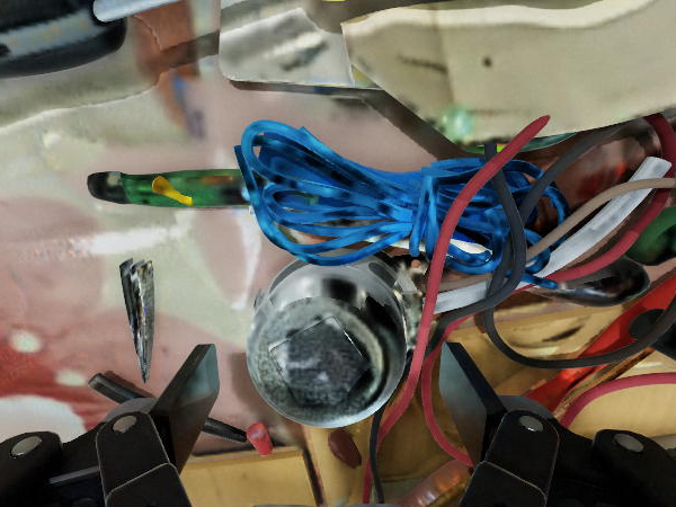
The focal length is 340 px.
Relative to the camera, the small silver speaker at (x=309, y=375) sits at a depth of 125 millimetres.
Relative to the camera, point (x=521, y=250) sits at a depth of 131 millimetres.
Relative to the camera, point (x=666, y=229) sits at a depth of 145 millimetres.
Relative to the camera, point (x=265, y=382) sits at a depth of 128 millimetres.
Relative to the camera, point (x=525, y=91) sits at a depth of 121 millimetres.
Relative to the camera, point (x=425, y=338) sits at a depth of 154 millimetres.
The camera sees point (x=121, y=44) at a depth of 117 millimetres.
